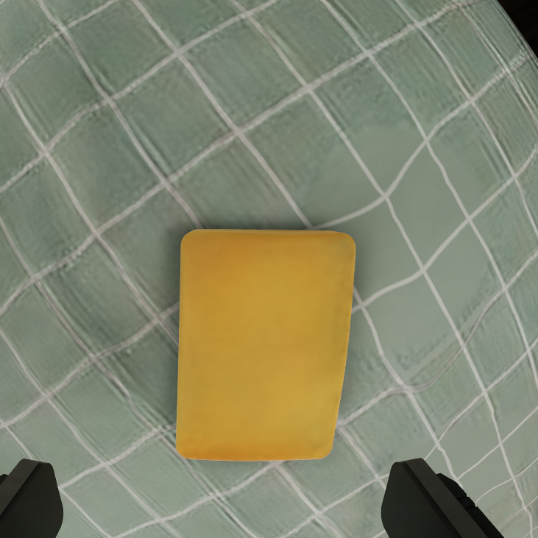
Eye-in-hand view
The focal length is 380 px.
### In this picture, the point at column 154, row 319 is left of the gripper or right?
Left

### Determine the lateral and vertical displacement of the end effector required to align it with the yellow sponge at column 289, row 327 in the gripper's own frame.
Right: 2.5 cm, up: 3.0 cm

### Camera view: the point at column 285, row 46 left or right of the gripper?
Right

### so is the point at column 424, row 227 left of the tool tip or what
No

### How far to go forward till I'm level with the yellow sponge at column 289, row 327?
Approx. 5.3 cm

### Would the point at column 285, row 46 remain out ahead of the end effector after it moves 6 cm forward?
Yes

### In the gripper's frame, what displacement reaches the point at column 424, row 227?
Right: 9.6 cm, up: 6.7 cm, forward: 8.3 cm

